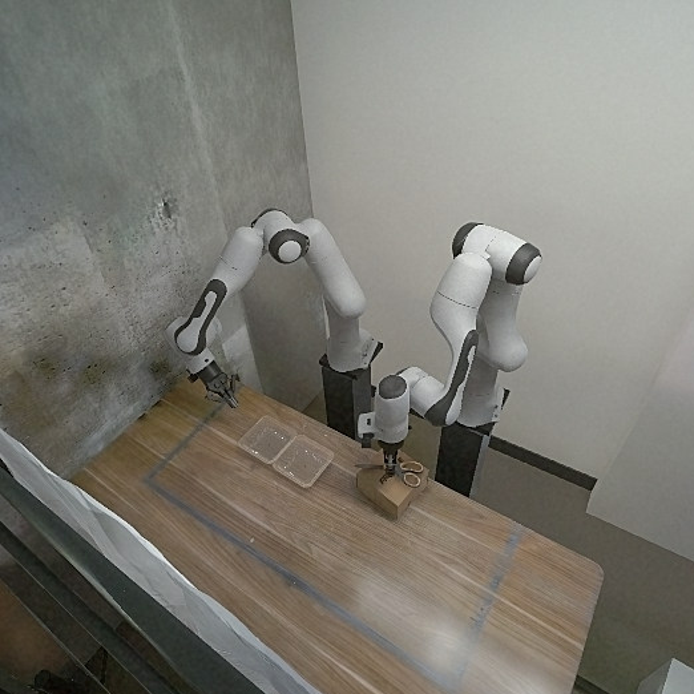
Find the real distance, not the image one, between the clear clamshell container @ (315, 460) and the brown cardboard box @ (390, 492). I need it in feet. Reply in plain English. The distance from the clear clamshell container @ (315, 460) to the brown cardboard box @ (390, 492) is 1.0 feet.
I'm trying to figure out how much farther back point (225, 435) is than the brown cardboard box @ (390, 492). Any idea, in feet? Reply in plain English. Point (225, 435) is farther from the camera than the brown cardboard box @ (390, 492) by 0.9 feet.
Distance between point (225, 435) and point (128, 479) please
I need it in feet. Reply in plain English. A string stretched from point (225, 435) to point (128, 479) would measure 1.1 feet.
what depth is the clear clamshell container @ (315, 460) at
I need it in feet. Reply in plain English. The camera is separated from the clear clamshell container @ (315, 460) by 5.2 feet.
